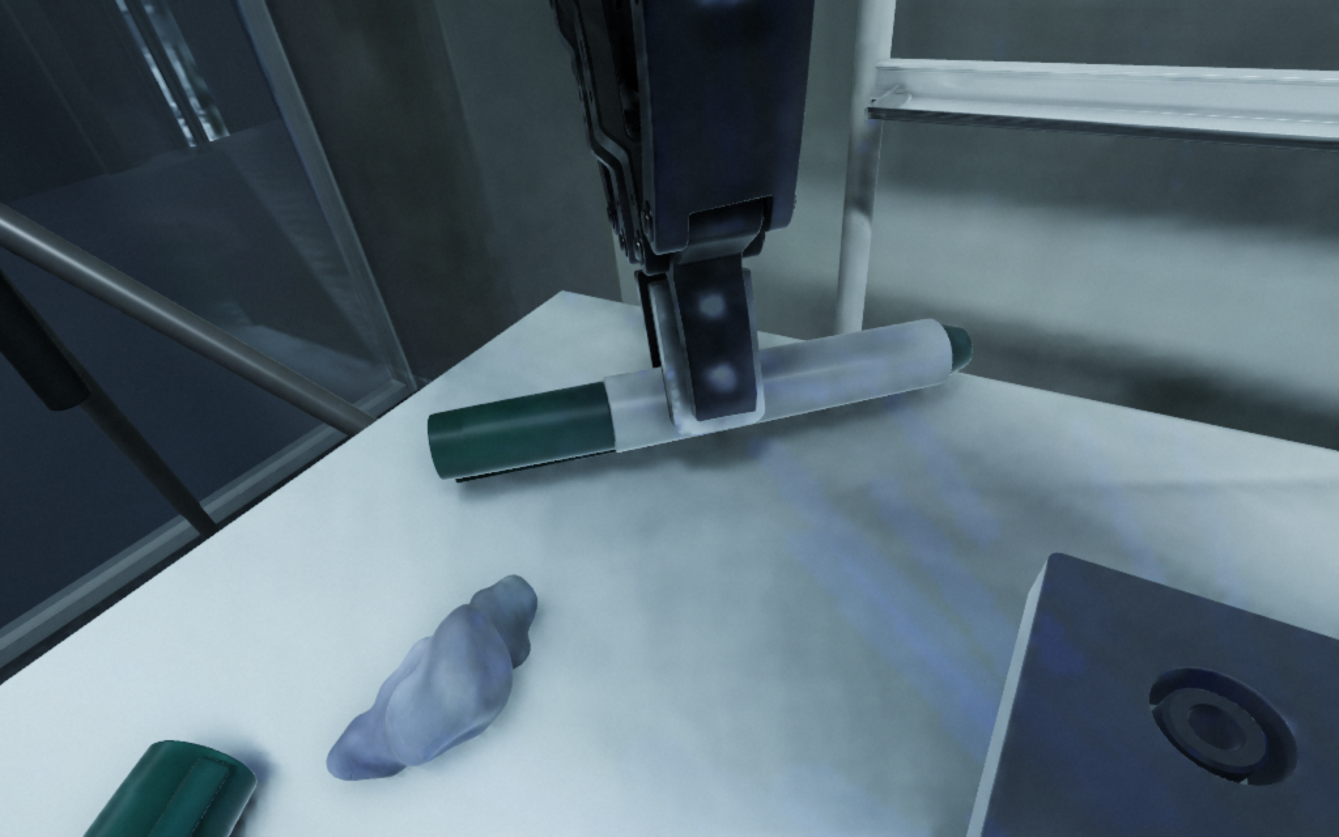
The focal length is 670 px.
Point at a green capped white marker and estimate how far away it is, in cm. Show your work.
Position in the image: (880, 349)
Endpoints: (852, 332), (865, 399)
Apparent span = √((865 - 852)² + (399 - 332)²) = 68 px
Real span ≈ 1.8 cm
Depth = focal length × real span / apparent span = 670 × 1.8 / 68 = 17.7 cm
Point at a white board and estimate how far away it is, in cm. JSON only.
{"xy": [1265, 97], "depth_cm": 47.6}
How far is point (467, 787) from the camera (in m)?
0.12
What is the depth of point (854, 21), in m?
0.87
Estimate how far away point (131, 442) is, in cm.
57.3
